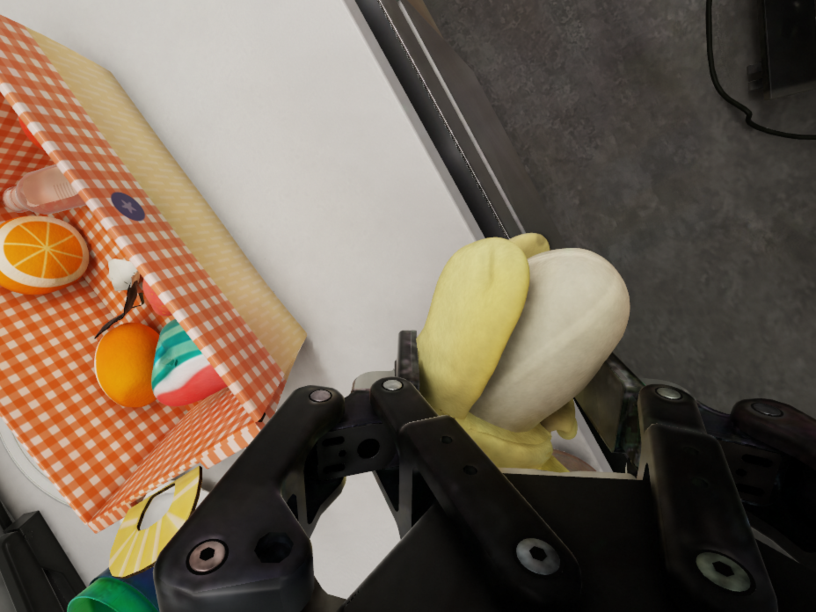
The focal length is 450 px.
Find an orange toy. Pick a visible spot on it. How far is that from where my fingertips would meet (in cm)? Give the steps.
Where the fingertips would meet: pixel (490, 351), depth ≈ 16.5 cm
Orange toy: pixel (39, 262), depth ≈ 30.8 cm
Ahead = object depth − fingertip depth = 30.8 − 16.5 = 14.3 cm
Right of the fingertips ≈ -26.7 cm
Down from the fingertips ≈ -3.6 cm
Straight-line distance = √(ahead² + right² + down²) = √(14.3² + (-26.7)² + (-3.6)²) = 30.5 cm
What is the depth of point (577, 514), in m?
0.08
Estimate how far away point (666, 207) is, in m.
0.96
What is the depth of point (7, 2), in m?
0.31
